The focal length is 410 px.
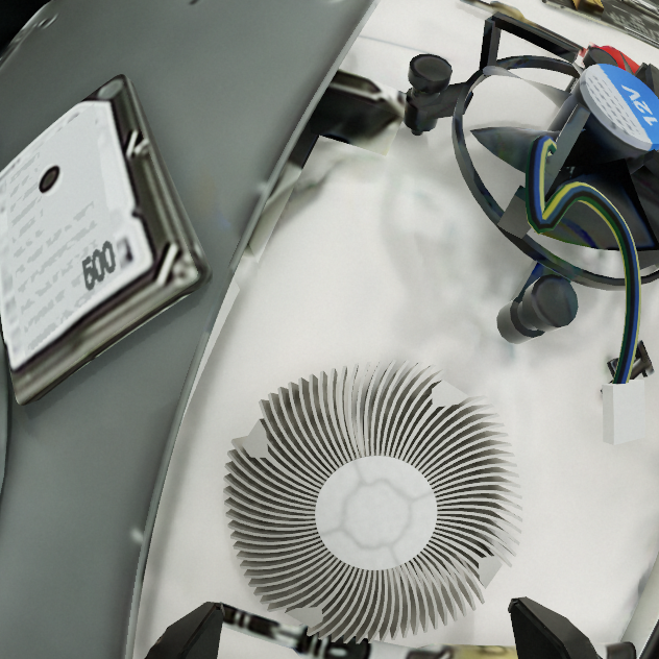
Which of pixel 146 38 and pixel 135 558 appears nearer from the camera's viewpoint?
pixel 135 558

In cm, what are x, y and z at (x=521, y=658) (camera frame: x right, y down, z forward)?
(4.9, 8.8, 7.4)

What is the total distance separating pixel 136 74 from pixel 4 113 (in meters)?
0.09

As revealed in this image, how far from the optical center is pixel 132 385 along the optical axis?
94mm

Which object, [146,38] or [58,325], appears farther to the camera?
[146,38]

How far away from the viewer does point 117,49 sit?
0.13 metres

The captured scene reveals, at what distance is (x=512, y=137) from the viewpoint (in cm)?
10.1

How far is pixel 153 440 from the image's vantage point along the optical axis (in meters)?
0.09

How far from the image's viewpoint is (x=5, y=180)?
109mm

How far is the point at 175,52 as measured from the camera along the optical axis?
0.12 metres

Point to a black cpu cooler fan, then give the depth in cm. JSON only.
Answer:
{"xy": [616, 141], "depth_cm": 8.3}

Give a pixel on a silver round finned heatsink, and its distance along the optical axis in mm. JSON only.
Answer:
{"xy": [341, 514], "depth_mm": 101}

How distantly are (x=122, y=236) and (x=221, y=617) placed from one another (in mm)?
107

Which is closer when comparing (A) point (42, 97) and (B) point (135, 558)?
(B) point (135, 558)

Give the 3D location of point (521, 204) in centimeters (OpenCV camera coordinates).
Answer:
(4.4, -2.9, 8.3)

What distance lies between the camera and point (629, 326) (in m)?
0.08

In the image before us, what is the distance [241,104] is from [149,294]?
0.211 ft

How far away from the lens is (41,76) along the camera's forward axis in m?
0.13

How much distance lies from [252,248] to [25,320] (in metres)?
0.07

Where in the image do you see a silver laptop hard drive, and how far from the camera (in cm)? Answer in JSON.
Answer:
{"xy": [69, 303], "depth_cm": 9.2}
